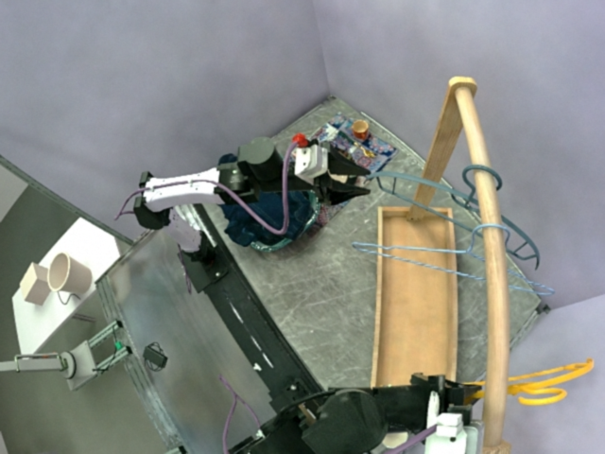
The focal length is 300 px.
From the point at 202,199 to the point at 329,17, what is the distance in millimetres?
733

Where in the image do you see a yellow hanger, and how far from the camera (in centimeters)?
(511, 390), 28.0 centimeters

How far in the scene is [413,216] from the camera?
2.914 ft

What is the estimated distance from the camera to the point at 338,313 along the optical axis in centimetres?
87.1

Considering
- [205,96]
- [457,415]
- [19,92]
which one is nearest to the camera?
[457,415]

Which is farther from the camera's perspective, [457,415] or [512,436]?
[512,436]

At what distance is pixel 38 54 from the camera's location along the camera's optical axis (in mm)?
450

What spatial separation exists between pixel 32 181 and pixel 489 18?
122.0cm

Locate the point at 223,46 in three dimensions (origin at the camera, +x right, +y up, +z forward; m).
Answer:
(-0.237, 0.541, 0.780)

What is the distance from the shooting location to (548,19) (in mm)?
295

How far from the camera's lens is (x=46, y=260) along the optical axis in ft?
4.50

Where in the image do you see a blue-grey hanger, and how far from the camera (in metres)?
(369,177), 0.551 metres

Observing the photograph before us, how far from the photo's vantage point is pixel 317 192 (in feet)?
1.80

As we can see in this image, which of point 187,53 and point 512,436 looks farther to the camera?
point 187,53

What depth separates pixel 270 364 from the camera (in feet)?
2.78

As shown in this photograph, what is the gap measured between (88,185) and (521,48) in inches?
47.53

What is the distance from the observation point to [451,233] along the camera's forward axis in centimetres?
83.9

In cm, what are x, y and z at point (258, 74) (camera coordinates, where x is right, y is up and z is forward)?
(-14.9, 51.8, 93.3)

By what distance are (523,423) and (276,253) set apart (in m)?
0.84
